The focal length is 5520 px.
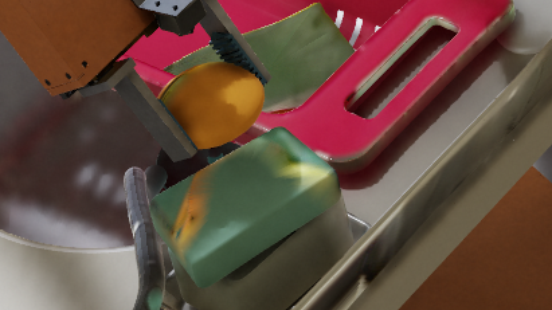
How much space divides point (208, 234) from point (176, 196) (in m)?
0.04

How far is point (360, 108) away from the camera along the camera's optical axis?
3.75 metres

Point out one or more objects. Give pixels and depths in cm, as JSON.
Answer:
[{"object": "orange scrubber", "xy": [210, 93], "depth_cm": 356.2}]

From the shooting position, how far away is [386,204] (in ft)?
12.07

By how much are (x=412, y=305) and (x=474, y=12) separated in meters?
0.89

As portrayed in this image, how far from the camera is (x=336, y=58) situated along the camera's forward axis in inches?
151.81

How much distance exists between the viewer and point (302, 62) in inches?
151.65

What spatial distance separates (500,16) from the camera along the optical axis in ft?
12.36

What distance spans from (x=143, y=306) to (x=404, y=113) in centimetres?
25.7

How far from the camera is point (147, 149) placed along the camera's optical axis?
13.013 ft

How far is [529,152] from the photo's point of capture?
371.0 cm

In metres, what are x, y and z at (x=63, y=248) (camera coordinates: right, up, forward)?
(-0.142, -0.063, 3.699)

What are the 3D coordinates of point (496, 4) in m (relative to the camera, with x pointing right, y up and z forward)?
(0.150, 0.103, 3.776)

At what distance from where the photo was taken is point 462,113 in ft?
12.24

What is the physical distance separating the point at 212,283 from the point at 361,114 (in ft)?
0.78
